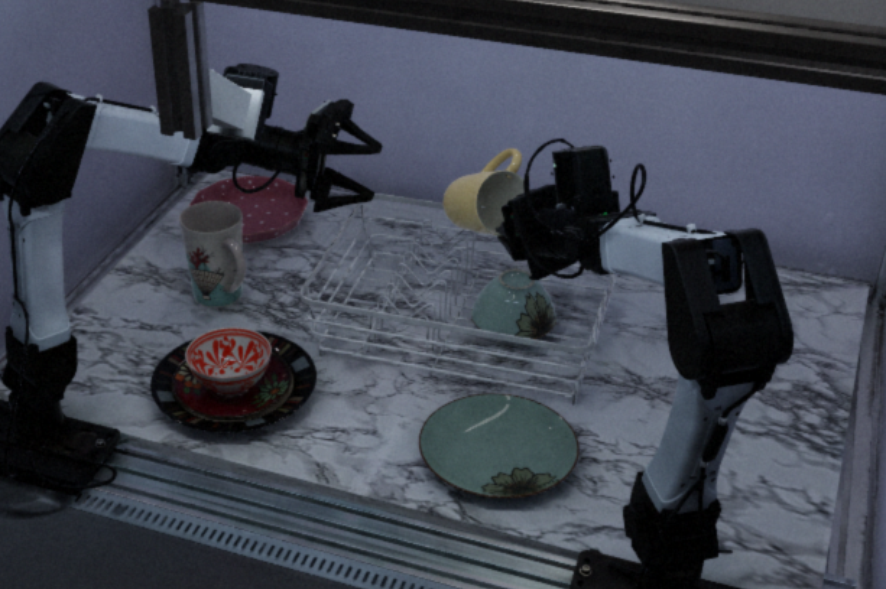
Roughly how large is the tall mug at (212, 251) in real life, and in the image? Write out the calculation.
Actual size ≈ 16.0 cm
Edges: (209, 200), (216, 307)
Size in the image = sqrt((216 - 209)^2 + (307 - 200)^2) = 107 px
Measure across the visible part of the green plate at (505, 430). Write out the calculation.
Actual size ≈ 20.1 cm
Edges: (419, 445), (579, 445)
Size in the image = 579 - 419 = 160 px
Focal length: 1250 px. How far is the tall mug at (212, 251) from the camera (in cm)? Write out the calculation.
Distance from the camera = focal length * actual size / size in the image = 1250 * 16.0 / 107 = 186.9 cm
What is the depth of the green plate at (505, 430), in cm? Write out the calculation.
Distance from the camera = focal length * actual size / size in the image = 1250 * 20.1 / 160 = 157.0 cm
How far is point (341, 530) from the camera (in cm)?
150.1
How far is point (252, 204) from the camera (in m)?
2.138
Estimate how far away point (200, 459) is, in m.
1.625
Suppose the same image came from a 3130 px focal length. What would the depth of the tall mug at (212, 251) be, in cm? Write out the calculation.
Distance from the camera = focal length * actual size / size in the image = 3130 * 16.0 / 107 = 468.0 cm
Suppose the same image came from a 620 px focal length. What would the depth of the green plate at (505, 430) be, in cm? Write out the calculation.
Distance from the camera = focal length * actual size / size in the image = 620 * 20.1 / 160 = 77.9 cm
